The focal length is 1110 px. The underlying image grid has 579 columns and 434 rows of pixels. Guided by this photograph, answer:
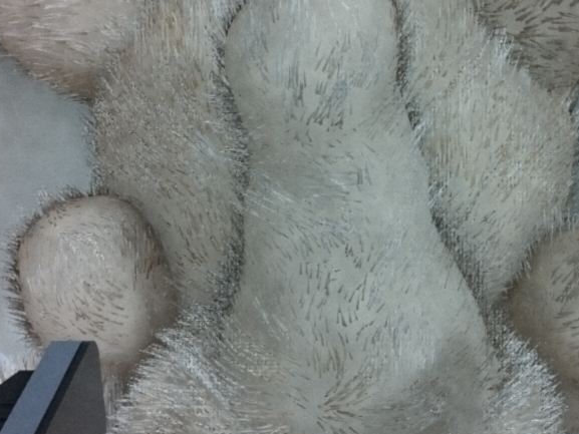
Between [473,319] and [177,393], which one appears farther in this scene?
[177,393]

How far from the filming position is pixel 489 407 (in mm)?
232

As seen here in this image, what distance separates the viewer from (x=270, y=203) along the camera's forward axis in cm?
20.5

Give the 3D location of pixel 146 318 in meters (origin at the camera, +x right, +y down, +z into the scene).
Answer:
(-0.035, 0.025, 0.274)

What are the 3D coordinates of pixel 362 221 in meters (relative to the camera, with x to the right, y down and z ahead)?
(0.013, 0.001, 0.202)

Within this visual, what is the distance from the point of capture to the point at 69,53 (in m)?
0.289

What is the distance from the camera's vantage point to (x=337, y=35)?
179 mm

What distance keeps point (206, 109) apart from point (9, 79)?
111 millimetres

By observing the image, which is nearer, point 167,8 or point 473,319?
point 473,319

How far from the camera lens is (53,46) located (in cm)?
28.9

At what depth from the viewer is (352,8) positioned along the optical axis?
18.2 cm

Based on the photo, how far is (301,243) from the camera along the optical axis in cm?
20.5

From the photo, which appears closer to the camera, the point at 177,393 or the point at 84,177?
the point at 177,393

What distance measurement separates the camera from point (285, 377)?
0.218 metres

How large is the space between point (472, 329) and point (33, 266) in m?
0.108
